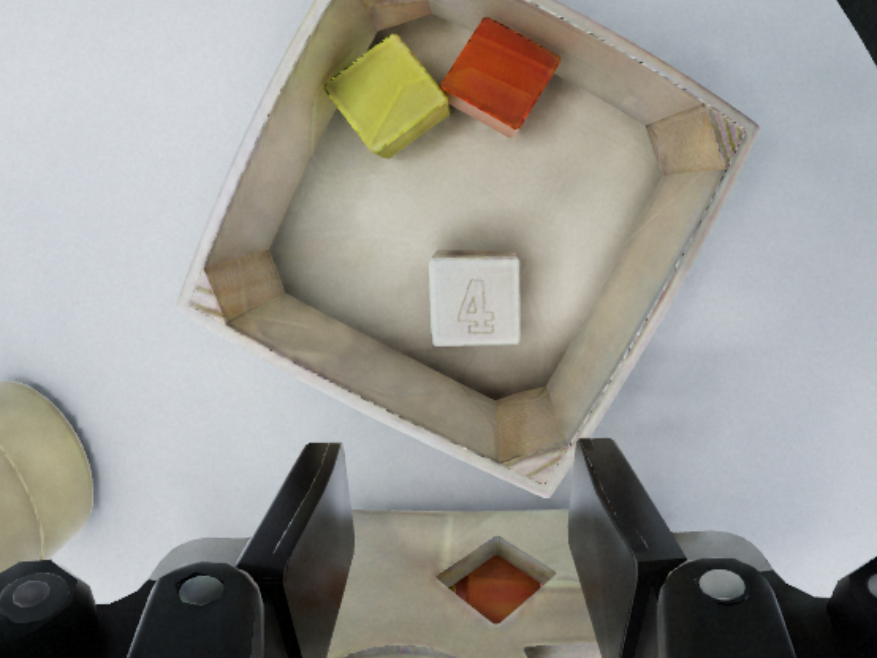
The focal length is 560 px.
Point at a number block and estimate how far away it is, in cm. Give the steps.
Location: (463, 288)
Edge pixels: (473, 250), (475, 344)
Apparent span = sqrt((475 - 473)^2 + (344 - 250)^2) = 94 px
Real span: about 3.3 cm
Distance = focal length * real span / apparent span = 560 * 3.3 / 94 = 19.7 cm
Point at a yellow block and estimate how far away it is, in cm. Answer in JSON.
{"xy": [380, 109], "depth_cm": 17.2}
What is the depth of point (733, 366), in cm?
22.1
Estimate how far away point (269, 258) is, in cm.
20.8
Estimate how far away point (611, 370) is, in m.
0.16
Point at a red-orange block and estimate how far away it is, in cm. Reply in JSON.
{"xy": [505, 92], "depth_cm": 16.9}
